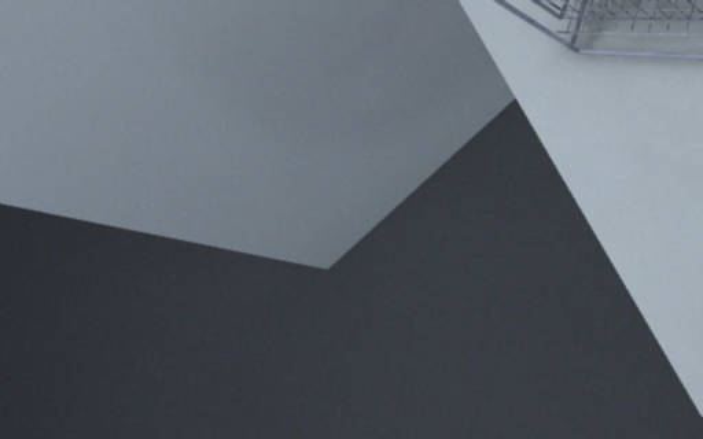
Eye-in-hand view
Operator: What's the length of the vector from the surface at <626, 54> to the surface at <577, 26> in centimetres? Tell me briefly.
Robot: Just about 4.6 centimeters.
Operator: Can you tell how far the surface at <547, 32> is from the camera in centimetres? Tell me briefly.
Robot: Roughly 54.7 centimeters from the viewpoint.
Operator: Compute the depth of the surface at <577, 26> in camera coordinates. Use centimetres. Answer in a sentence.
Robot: That's 56.9 centimeters.
